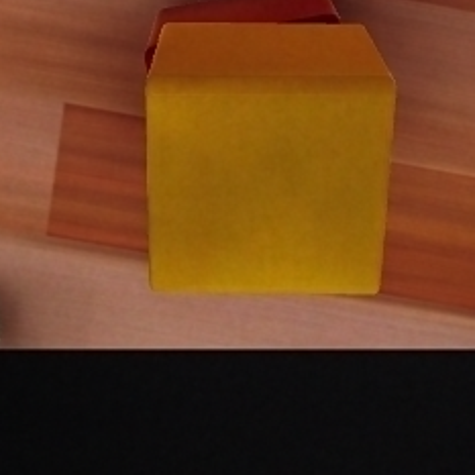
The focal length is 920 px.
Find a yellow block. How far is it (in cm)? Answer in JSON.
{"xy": [282, 155], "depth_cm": 11.0}
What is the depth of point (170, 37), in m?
0.124
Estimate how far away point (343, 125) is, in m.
0.109
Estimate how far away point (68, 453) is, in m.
0.020
